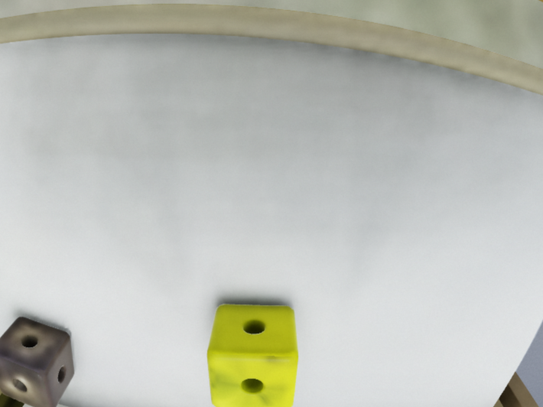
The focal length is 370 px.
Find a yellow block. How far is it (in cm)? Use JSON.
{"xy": [251, 343], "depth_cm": 13.5}
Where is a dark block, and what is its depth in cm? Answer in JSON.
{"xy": [47, 356], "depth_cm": 15.2}
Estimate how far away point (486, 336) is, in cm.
16.8
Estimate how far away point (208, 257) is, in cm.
15.4
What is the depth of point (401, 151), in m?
0.136
